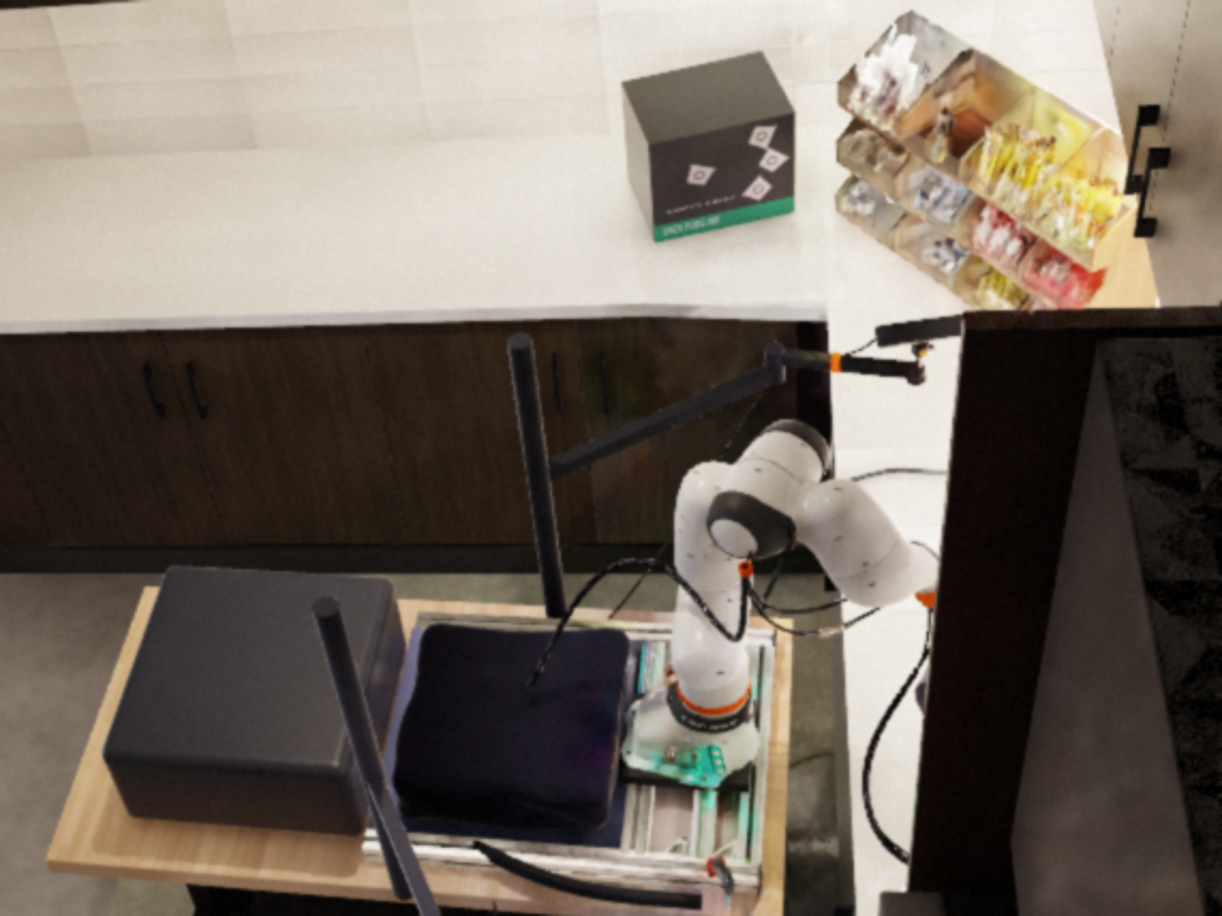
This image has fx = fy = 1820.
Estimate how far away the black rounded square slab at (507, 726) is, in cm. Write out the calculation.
True size ~ 36.8 cm
Endpoints: (402, 721), (626, 732)
Size in pixels = sqrt((626 - 402)**2 + (732 - 721)**2) = 224 px
Depth = focal length * true size / size in pixels = 1820 * 36.8 / 224 = 299.0 cm
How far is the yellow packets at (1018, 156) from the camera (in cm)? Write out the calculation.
True size ~ 13.1 cm
Endpoints: (984, 135), (1046, 174)
Size in pixels = sqrt((1046 - 984)**2 + (174 - 135)**2) = 73 px
Depth = focal length * true size / size in pixels = 1820 * 13.1 / 73 = 326.6 cm
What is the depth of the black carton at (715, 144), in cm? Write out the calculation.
True size ~ 37.7 cm
Endpoints: (627, 164), (796, 127)
Size in pixels = sqrt((796 - 627)**2 + (164 - 127)**2) = 173 px
Depth = focal length * true size / size in pixels = 1820 * 37.7 / 173 = 396.6 cm
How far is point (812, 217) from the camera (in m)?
3.779
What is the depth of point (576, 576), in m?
4.344
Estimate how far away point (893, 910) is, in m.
1.703
